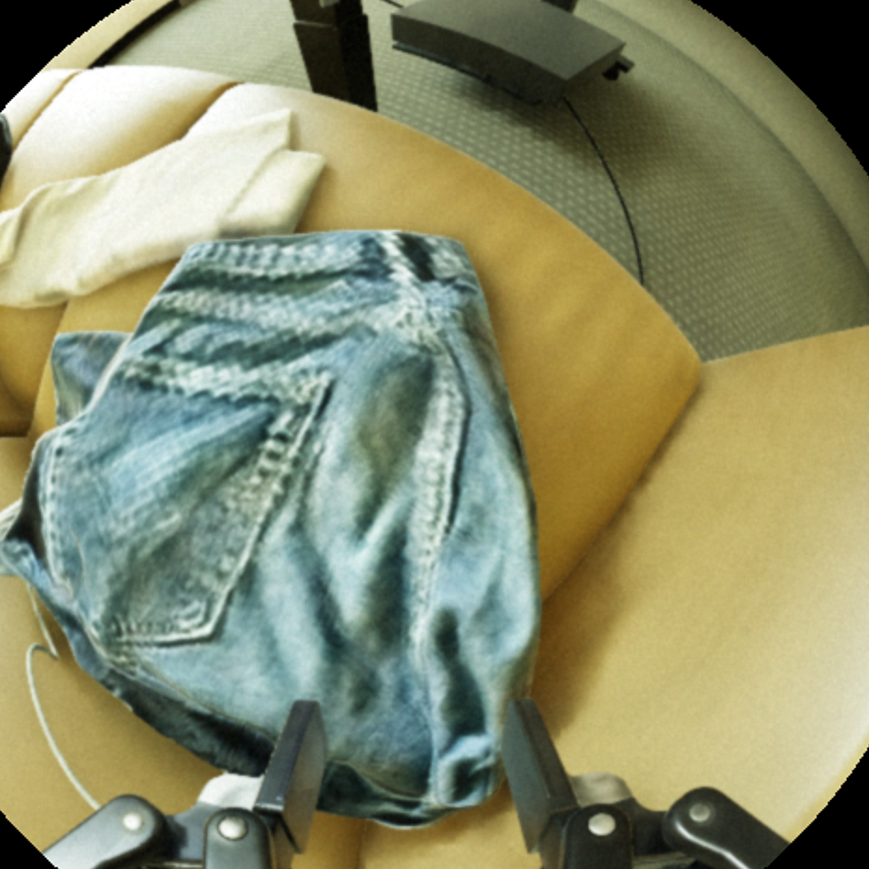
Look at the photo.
**Where's the cream cloth located at 154,221 relative to the claw, left or right? Return JSON.**
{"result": "left"}

**How far does the hand need to go straight ahead to be even with the blue denim jeans located at 303,548? [cm] Return JSON.**
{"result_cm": 8.0}

**How far do I need to slide sideways to line up with the blue denim jeans located at 303,548? [cm] Return JSON. Positive means right.**
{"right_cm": -5.0}

